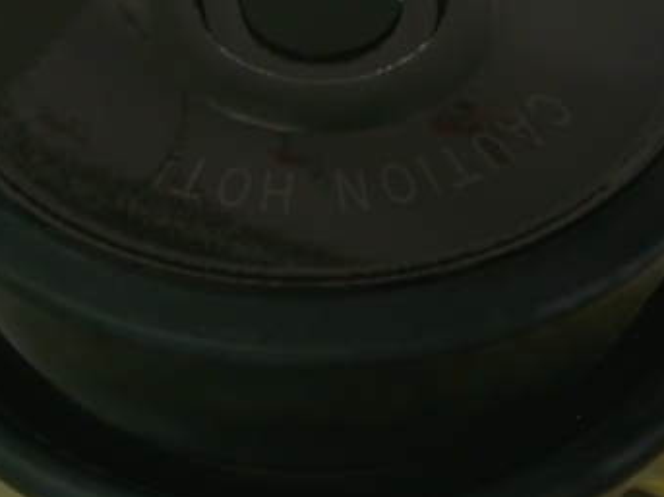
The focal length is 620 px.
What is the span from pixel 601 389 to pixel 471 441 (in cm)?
1.2

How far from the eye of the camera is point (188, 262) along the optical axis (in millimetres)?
37

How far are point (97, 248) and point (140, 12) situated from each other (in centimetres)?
2.2

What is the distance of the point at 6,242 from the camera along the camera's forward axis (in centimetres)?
3.6

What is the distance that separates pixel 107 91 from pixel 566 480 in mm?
42

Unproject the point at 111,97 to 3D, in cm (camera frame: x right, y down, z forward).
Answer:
(-1.6, -1.0, 4.4)

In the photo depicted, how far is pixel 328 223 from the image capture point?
0.128 feet

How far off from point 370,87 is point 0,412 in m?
0.036

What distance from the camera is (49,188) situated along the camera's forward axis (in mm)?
40

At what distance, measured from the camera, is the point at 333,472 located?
0.047m

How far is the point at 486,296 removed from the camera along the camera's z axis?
0.036m

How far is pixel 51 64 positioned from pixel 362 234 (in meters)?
0.027

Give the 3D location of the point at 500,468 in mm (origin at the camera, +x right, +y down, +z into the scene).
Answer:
(13, 18, 48)

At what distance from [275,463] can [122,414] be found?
0.012m

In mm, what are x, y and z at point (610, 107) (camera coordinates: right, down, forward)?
(19, -9, 45)

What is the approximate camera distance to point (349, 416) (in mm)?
39

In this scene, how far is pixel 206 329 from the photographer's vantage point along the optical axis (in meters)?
0.034

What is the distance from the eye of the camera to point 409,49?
0.157 ft
